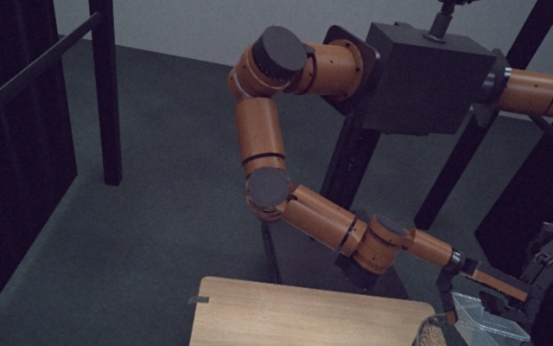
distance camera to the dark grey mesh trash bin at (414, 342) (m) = 0.98
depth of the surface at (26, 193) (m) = 1.79
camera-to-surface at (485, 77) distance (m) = 1.16
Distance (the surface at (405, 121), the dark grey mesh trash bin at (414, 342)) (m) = 0.62
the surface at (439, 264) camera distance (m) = 0.80
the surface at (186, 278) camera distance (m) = 1.99
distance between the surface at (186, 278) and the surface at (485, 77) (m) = 1.58
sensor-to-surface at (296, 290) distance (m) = 1.32
